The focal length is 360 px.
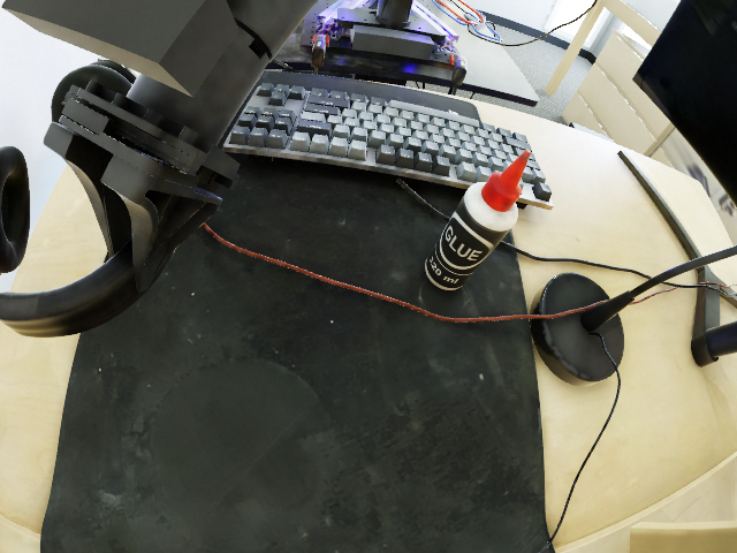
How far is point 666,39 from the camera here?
0.362 metres

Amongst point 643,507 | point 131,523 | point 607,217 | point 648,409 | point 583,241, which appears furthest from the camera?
point 607,217

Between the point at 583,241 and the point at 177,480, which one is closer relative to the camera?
the point at 177,480

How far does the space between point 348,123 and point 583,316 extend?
30.6cm

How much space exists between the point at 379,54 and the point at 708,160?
1.979 feet

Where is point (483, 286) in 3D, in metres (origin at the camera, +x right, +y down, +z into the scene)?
(0.107, 0.009, 0.325)

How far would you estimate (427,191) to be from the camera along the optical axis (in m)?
0.369

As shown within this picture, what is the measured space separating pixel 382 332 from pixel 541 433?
0.166m

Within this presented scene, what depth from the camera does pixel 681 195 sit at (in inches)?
20.90

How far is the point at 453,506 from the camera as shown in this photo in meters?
0.227

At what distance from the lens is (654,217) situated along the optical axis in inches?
18.11

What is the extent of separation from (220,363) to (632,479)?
0.406 m

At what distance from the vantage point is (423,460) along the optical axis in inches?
9.55

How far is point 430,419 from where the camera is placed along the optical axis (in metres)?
0.258

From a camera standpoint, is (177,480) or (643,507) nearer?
(177,480)

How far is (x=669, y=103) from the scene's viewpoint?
1.349ft

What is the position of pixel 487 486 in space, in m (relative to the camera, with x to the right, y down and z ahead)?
(0.093, 0.165, 0.238)
